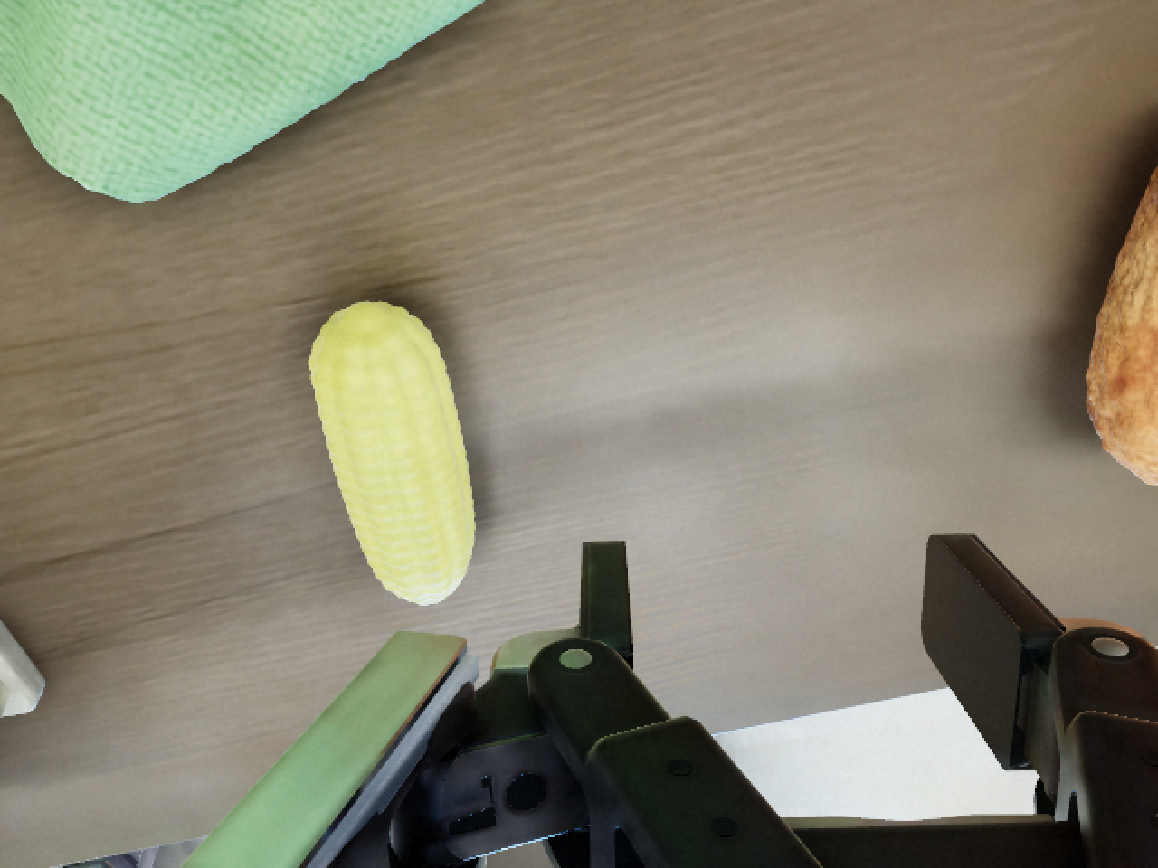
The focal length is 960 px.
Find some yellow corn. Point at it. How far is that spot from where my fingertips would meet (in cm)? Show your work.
Where the fingertips would meet: pixel (770, 580), depth: about 16.8 cm
Yellow corn: pixel (368, 424), depth: about 21.6 cm
Ahead = object depth - fingertip depth = 21.6 - 16.8 = 4.8 cm
Right of the fingertips: about -8.1 cm
Down from the fingertips: about -2.8 cm
Straight-line distance = sqrt(ahead^2 + right^2 + down^2) = sqrt(4.8^2 + (-8.1)^2 + (-2.8)^2) = 9.8 cm
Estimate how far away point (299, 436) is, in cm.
25.6
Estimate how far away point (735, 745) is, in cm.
161.7
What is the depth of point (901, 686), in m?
0.349
